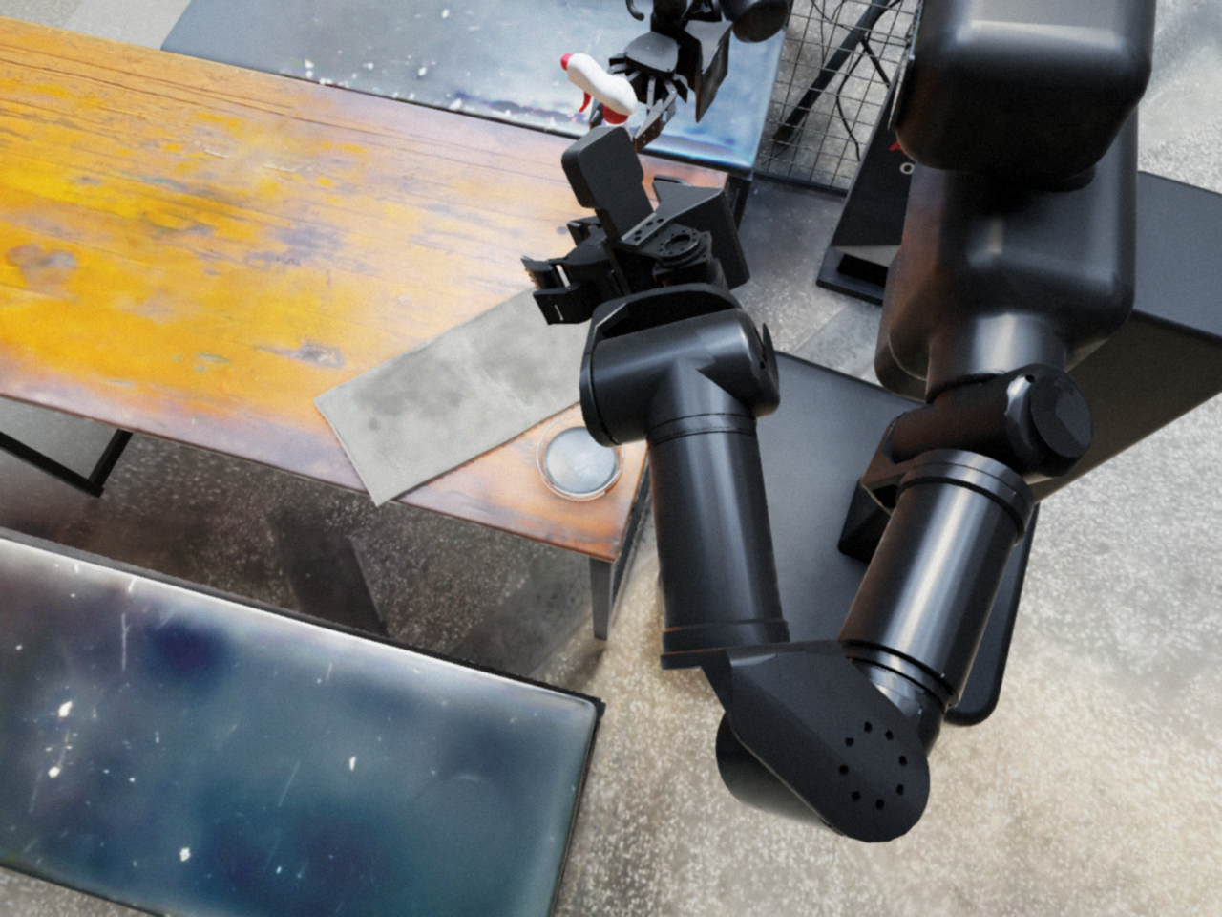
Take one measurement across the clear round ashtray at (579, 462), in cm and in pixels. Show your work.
Actual size: about 11.2 cm
Endpoints: (542, 434), (613, 487)
Size in pixels = sqrt((613 - 542)^2 + (487 - 434)^2) = 89 px
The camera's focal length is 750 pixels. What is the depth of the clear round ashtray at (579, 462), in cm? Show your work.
Distance = focal length * actual size / size in pixels = 750 * 11.2 / 89 = 94.4 cm
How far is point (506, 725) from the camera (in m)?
1.054
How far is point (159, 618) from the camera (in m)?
1.102
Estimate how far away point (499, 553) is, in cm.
164.0
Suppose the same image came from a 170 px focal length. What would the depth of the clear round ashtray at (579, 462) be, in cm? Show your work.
Distance = focal length * actual size / size in pixels = 170 * 11.2 / 89 = 21.4 cm
